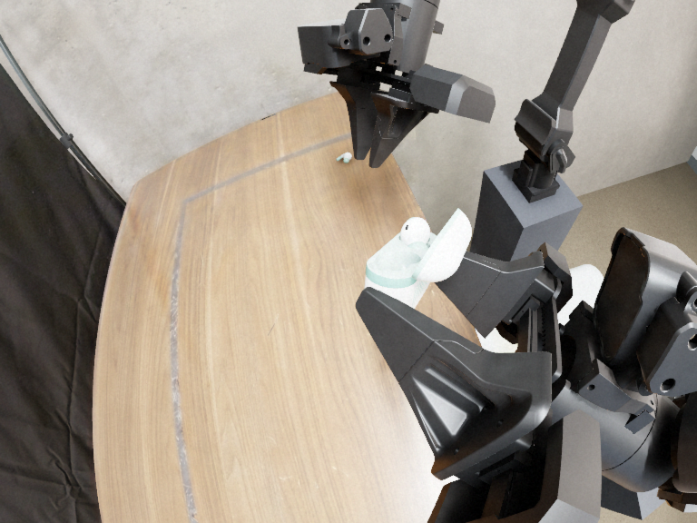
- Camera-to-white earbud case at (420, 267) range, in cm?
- approximately 10.9 centimetres
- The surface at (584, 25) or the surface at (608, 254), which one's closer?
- the surface at (584, 25)
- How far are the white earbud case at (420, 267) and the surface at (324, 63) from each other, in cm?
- approximately 16.1 centimetres
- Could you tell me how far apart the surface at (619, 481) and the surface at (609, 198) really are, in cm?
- approximately 193.9 centimetres
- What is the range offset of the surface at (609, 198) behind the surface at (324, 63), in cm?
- approximately 117.2 centimetres
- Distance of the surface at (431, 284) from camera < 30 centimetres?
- no
